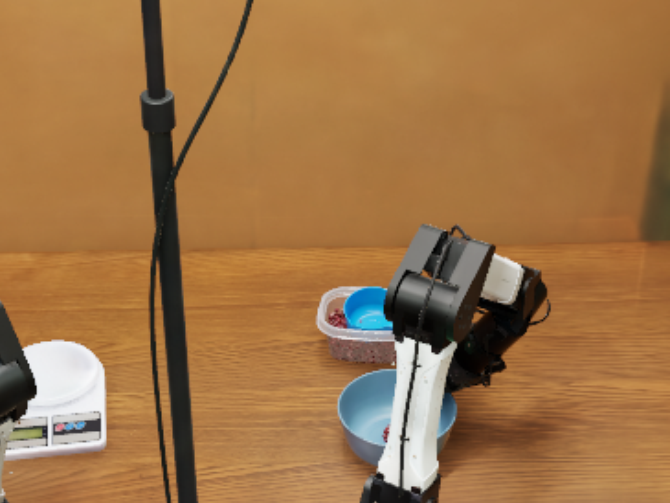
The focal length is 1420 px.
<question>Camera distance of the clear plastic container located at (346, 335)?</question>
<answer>213 centimeters</answer>
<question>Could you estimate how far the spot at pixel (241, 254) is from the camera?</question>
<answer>243 centimeters</answer>
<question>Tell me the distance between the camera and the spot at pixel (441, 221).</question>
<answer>243 centimeters</answer>
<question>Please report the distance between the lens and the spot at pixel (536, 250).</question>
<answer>244 centimeters</answer>
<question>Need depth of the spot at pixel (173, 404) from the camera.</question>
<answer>160 centimeters</answer>
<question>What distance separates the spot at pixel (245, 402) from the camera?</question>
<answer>211 centimeters</answer>
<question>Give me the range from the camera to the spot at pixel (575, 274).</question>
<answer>238 centimeters</answer>
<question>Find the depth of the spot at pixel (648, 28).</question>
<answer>223 centimeters</answer>
